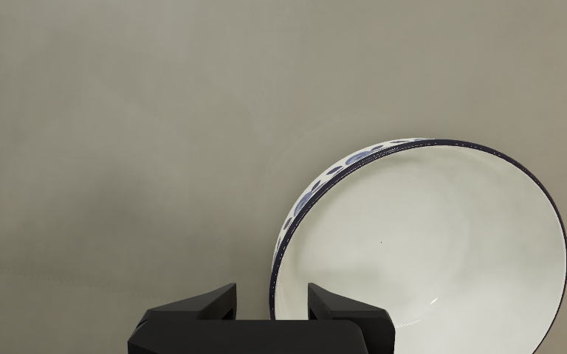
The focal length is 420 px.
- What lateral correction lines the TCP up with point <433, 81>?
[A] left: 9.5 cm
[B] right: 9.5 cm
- B
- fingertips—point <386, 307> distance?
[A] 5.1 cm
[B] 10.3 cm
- B
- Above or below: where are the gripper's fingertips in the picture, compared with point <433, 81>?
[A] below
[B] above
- A
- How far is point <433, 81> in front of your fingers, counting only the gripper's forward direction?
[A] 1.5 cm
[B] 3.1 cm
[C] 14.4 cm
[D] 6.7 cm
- D
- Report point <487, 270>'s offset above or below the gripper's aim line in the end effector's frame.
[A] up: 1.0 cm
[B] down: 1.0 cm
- B
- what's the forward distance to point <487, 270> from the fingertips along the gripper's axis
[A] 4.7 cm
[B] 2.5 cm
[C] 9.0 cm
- A
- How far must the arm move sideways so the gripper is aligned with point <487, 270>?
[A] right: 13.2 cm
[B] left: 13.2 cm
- A
